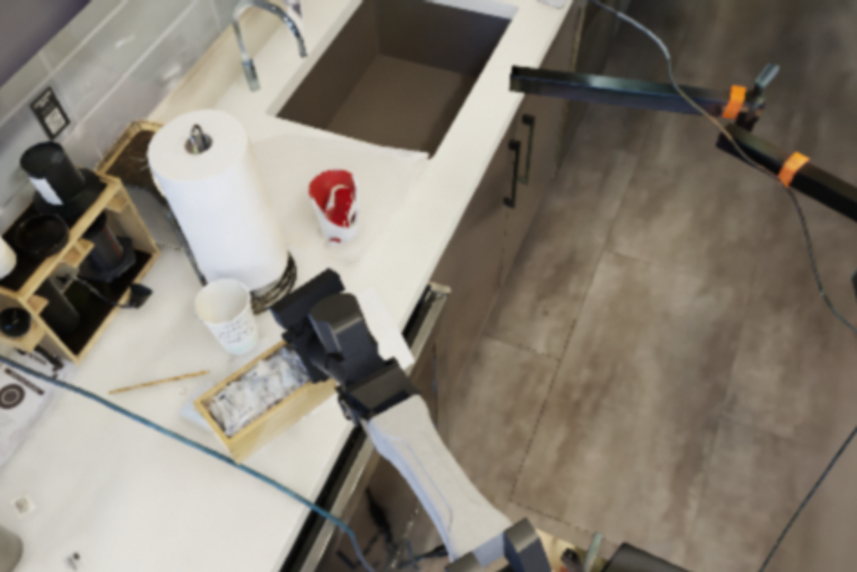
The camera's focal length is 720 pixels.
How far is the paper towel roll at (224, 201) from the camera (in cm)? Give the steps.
True span ≈ 30.2 cm
Edges: (182, 114), (265, 285)
Span in the image = √((265 − 182)² + (285 − 114)²) = 190 px
Depth = focal length × true span / span in the image = 720 × 30.2 / 190 = 114.4 cm
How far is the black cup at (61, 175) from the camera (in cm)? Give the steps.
True span ≈ 11.5 cm
Edges: (50, 141), (74, 215)
Span in the image = √((74 − 50)² + (215 − 141)²) = 78 px
Depth = focal length × true span / span in the image = 720 × 11.5 / 78 = 106.2 cm
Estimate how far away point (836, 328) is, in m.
2.152
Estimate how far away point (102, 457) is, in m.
1.122
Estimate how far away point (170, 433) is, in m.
1.037
